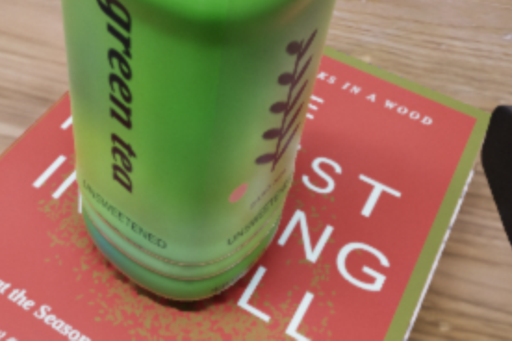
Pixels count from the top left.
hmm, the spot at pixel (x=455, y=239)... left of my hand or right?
right
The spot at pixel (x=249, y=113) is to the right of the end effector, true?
yep
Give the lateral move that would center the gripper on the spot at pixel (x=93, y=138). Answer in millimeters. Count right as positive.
-29
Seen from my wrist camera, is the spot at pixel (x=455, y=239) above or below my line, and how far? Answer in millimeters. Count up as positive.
-138
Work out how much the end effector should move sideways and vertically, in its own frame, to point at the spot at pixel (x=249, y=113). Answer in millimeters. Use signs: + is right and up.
[10, -23]
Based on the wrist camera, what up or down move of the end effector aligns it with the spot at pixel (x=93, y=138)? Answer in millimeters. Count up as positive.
-43
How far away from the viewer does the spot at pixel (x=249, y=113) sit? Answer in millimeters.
160
